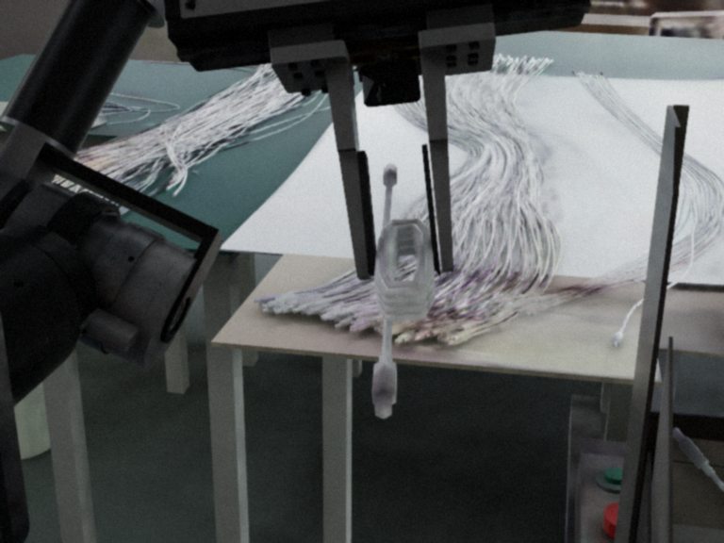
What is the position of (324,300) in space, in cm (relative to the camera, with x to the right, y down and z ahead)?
(-3.8, 2.9, 99.7)

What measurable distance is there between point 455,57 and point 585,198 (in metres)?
1.06

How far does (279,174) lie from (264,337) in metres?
0.60

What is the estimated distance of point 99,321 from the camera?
1.983 feet

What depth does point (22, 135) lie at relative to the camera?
64.7 centimetres

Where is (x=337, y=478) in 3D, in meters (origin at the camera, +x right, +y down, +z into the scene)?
(-0.042, 0.346, 1.643)

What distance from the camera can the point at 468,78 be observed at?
7.349ft

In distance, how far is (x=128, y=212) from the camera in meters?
1.32

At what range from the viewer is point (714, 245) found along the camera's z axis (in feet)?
3.94

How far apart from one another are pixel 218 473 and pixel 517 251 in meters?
0.62

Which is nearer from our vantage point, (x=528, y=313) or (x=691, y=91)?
(x=528, y=313)

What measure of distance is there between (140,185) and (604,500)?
34.19 inches

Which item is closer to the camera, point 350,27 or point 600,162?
point 350,27

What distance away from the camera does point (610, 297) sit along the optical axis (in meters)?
1.04

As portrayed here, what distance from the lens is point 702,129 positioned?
1792 millimetres

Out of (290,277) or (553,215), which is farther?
(553,215)

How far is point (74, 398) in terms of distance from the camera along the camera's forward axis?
1532 mm

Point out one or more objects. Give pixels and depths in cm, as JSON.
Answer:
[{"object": "white hank", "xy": [404, 296], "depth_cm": 32.1}, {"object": "long white cords", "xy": [518, 138], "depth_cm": 171.0}, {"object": "cable connector", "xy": [693, 453], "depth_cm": 54.1}]
